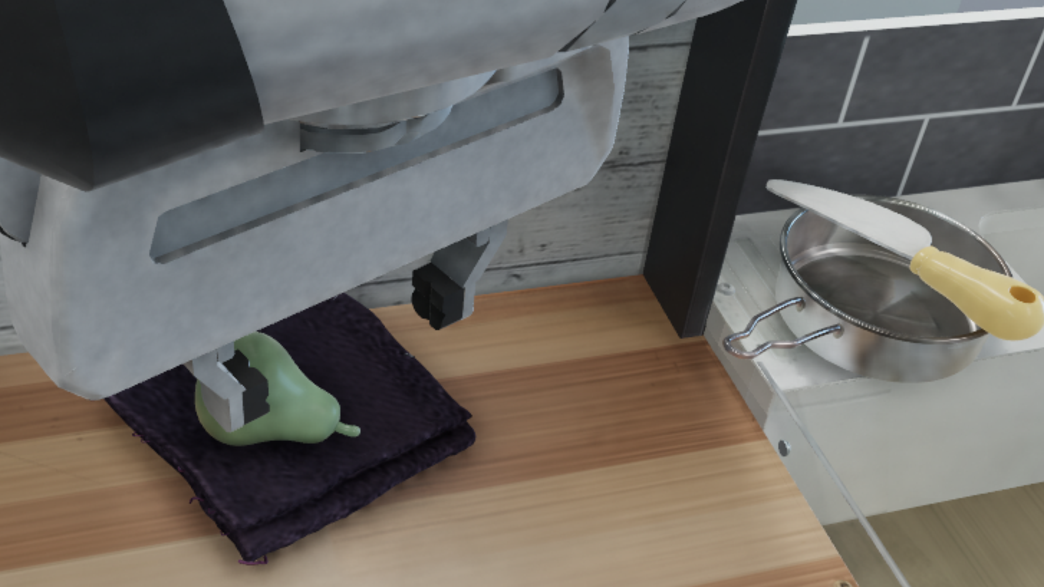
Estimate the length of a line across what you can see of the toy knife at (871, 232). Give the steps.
Real size ≈ 13.0 cm
Edges: (775, 179), (1042, 327)
Apparent size = sqrt((1042 - 775)^2 + (327 - 179)^2) = 305 px
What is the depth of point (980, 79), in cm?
55.7
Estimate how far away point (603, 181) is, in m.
0.517
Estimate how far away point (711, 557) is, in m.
0.441
